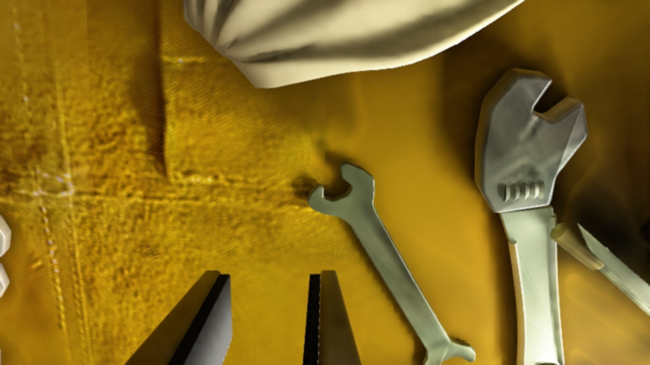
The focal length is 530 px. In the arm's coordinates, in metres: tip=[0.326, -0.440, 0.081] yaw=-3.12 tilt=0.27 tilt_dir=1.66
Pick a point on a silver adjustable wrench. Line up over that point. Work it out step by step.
Silver adjustable wrench: at (548, 139)
Where the gripper would land: (282, 205)
Error right in the picture ~ 0.096 m
Error up in the picture ~ 0.032 m
Picture right, in the arm's axes = (cos(yaw), sin(yaw)) = (cos(-3.12), sin(-3.12)) = (-1.000, -0.022)
Picture up, in the arm's axes = (-sin(yaw), cos(yaw)) = (0.022, -1.000)
Move = error right * picture right + error up * picture up = 0.096 * (-1.000, -0.022) + 0.032 * (0.022, -1.000) = (-0.095, -0.034) m
Goal = tip + move = (0.326, -0.440) + (-0.095, -0.034) = (0.231, -0.474) m
Length of the move = sqrt((-0.095)**2 + (-0.034)**2) = 0.101 m
Lined up before moving (within 0.02 m)? 0.101 >= 0.02, so no
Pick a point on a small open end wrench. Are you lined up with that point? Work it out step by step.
Small open end wrench: at (402, 286)
Where the gripper would land: (282, 205)
Error right in the picture ~ 0.049 m
Error up in the picture ~ -0.036 m
Picture right, in the arm's axes = (cos(yaw), sin(yaw)) = (cos(-3.12), sin(-3.12)) = (-1.000, -0.022)
Picture up, in the arm's axes = (-sin(yaw), cos(yaw)) = (0.022, -1.000)
Move = error right * picture right + error up * picture up = 0.049 * (-1.000, -0.022) + (-0.036) * (0.022, -1.000) = (-0.050, 0.035) m
Goal = tip + move = (0.326, -0.440) + (-0.050, 0.035) = (0.276, -0.405) m
Length of the move = sqrt((-0.050)**2 + 0.035**2) = 0.061 m
Lined up (within 0.02 m)? 0.061 >= 0.02, so no
